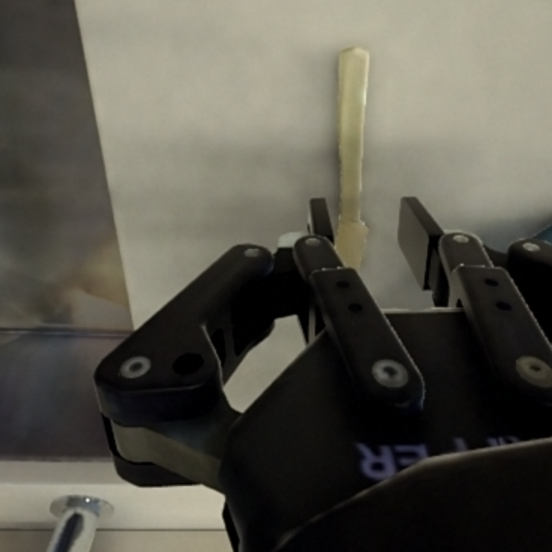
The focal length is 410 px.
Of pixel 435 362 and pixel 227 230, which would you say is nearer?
pixel 435 362

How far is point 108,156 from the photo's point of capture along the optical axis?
17.8 cm

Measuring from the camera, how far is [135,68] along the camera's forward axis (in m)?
0.150

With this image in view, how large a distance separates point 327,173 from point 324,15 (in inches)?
2.66

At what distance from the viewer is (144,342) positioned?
0.089 metres

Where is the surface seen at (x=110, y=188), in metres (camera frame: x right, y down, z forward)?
(-0.077, -0.043, 0.189)

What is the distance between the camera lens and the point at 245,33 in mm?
140

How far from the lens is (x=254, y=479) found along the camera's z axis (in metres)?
0.068

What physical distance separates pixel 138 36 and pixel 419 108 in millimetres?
115

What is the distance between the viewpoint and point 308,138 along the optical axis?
6.71 inches

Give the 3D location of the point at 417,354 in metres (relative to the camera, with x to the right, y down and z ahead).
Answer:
(0.029, 0.015, 0.087)

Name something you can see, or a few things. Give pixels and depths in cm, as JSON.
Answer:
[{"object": "knife", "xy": [354, 105], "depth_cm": 15.6}]

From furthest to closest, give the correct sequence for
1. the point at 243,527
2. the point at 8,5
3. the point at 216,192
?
1. the point at 8,5
2. the point at 216,192
3. the point at 243,527

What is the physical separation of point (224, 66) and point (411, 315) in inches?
4.60

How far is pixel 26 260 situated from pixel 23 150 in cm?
13.3

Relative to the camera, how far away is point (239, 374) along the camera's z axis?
29.2 cm

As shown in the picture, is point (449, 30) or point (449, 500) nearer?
point (449, 500)

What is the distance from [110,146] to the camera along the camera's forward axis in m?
0.174
